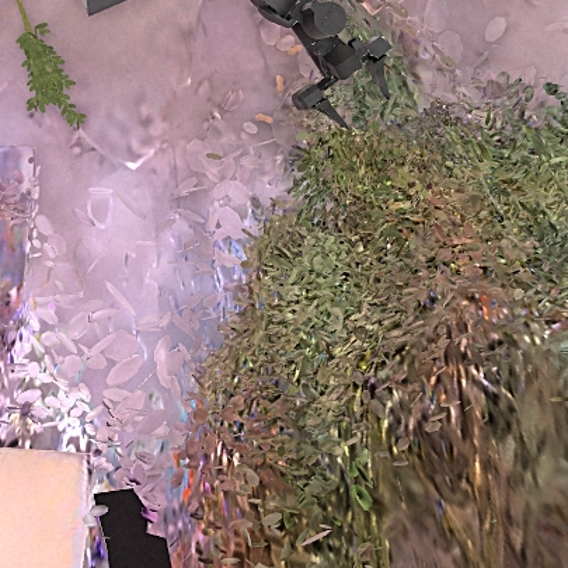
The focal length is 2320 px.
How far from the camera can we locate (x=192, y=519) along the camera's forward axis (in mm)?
4116

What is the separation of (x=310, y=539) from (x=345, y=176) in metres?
0.617

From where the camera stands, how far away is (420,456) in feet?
12.643

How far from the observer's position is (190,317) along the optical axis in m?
4.226

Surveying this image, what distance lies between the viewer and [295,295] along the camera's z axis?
4.123 m

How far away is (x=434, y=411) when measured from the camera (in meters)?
3.874

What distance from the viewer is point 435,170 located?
163.49 inches

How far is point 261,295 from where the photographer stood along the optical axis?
415.2 centimetres

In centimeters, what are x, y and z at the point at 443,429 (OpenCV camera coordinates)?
(26.7, 24.4, 386.4)

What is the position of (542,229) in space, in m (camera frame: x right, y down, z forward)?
(0.440, -0.093, 3.942)

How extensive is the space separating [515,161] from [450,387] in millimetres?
590

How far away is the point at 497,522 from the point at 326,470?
1.043 feet

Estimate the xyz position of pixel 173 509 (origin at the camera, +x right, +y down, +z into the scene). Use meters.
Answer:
(-0.198, 0.403, 4.134)

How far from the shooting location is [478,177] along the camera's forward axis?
13.415 ft

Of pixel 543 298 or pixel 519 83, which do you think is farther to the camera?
pixel 519 83

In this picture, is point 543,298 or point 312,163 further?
point 312,163

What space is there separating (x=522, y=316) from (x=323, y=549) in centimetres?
53.4

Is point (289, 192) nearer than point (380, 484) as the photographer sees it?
No

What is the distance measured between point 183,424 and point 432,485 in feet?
1.683

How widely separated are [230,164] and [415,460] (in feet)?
2.476

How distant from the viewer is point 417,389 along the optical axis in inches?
151.71
